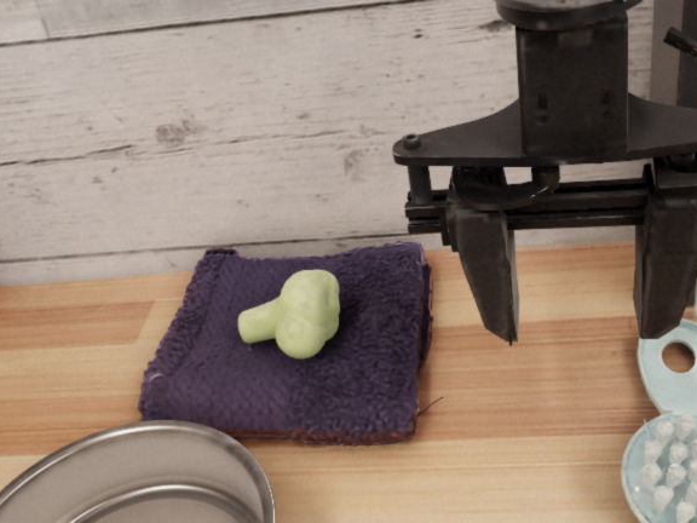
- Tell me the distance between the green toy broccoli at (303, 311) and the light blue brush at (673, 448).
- approx. 0.139 meters
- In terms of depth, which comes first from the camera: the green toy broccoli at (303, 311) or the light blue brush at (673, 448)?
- the light blue brush
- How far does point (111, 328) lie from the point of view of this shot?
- approx. 0.380 meters
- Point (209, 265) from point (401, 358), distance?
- approx. 0.115 meters
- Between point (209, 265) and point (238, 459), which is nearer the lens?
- point (238, 459)
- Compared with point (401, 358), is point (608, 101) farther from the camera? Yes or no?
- no
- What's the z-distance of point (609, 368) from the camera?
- approx. 0.308 meters
